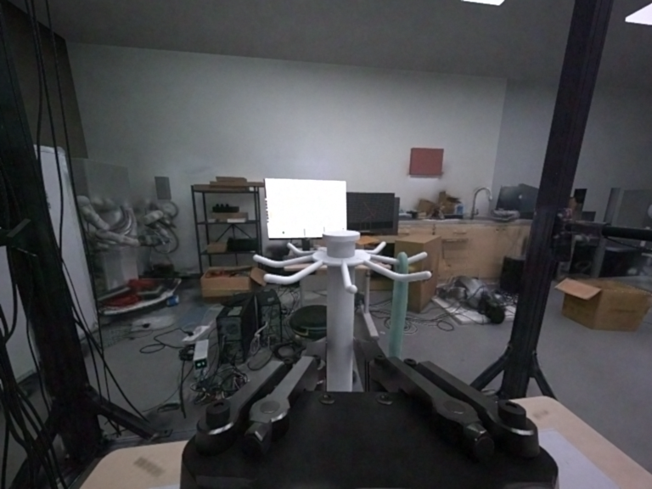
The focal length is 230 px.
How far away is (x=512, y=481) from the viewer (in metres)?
0.05

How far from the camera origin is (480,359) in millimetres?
1570

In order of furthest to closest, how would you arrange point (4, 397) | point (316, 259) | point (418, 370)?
point (4, 397), point (316, 259), point (418, 370)

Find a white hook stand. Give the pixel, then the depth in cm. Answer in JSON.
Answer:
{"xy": [340, 296], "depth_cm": 14.7}

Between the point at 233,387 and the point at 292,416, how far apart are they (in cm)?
152.1

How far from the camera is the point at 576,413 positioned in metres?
1.18

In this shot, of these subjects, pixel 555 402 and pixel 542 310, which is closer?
pixel 555 402

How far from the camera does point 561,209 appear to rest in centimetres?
98.1

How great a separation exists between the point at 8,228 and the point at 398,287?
117.9cm

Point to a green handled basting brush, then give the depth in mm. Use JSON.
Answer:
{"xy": [396, 319], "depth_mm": 155}

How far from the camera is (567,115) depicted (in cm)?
92.6

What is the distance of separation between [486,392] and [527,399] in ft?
3.08

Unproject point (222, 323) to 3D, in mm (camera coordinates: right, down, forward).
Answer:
(-661, 509, 1452)

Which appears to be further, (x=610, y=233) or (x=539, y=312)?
(x=539, y=312)

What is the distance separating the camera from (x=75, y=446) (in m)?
0.91

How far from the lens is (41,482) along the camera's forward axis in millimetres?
882

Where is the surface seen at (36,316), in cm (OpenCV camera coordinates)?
(-103.9, 25.7, 81.1)

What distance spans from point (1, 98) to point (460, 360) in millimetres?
2463

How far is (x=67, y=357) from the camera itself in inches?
34.44
